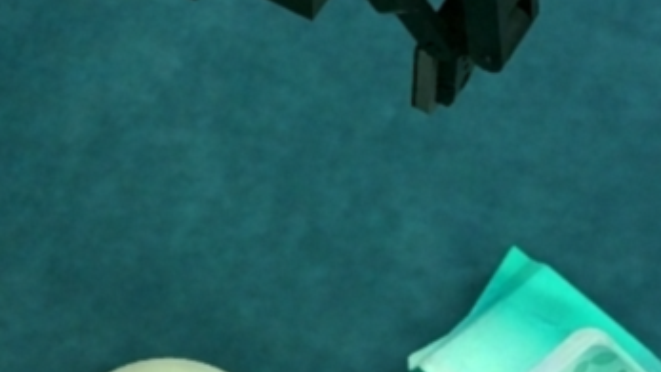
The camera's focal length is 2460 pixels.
- What's the camera's distance to the spot at (461, 73)? Roughly is fine.
- 80 centimetres
- Report the depth value at the spot at (300, 283). Roughly is fine.
- 114 centimetres
- Give me the depth of the spot at (498, 155). Roughly is fine.
- 118 centimetres
- What's the range from the camera to the spot at (193, 317)? Roughly is fine.
- 113 centimetres
- Give me the range from the camera to the spot at (250, 248). Roughly is fine.
- 115 centimetres
- Give me the range from the camera to the spot at (309, 113). Roughly is fine.
- 119 centimetres
